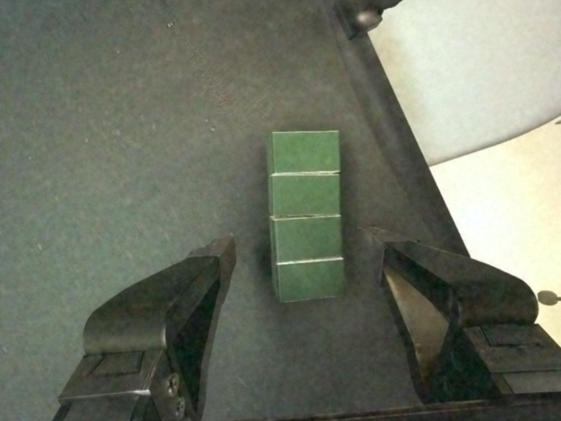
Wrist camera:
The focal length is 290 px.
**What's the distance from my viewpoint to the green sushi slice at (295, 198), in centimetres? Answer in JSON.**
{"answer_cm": 14.9}

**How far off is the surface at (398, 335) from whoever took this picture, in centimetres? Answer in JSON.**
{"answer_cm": 20.1}

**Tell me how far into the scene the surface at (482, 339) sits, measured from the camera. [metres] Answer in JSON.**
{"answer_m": 0.070}

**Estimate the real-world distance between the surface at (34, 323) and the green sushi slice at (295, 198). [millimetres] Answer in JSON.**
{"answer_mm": 171}

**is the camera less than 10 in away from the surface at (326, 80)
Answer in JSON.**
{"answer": true}

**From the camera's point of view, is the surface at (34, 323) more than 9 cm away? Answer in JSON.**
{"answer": true}

